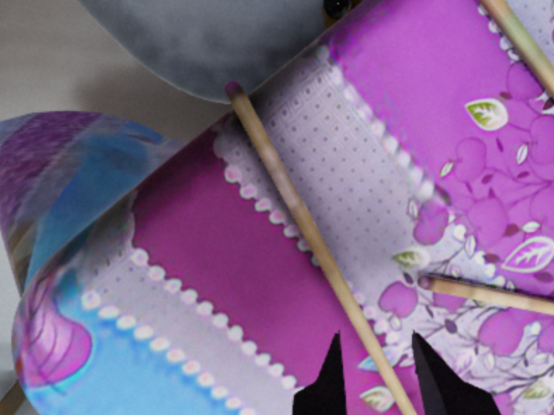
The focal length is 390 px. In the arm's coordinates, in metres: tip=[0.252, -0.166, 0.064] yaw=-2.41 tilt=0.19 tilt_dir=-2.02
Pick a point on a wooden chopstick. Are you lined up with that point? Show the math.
Wooden chopstick: pixel (342, 287)
Spot straight below the gripper: (346, 276)
Offset right in the image ~ -0.003 m
Offset up in the image ~ -0.001 m
Image right, in the arm's axes = (cos(yaw), sin(yaw)) = (cos(-2.41), sin(-2.41)) = (-0.744, -0.668)
Image up, in the arm's axes = (-sin(yaw), cos(yaw)) = (0.668, -0.744)
Move = offset right * image right + offset up * image up = -0.003 * (-0.744, -0.668) + (-0.001) * (0.668, -0.744) = (0.002, 0.003) m
Goal = tip + move = (0.252, -0.166) + (0.002, 0.003) = (0.254, -0.163) m
Length of the move = sqrt(0.002**2 + 0.003**2) = 0.004 m
Lined up (within 0.02 m)? 0.004 < 0.02, so yes
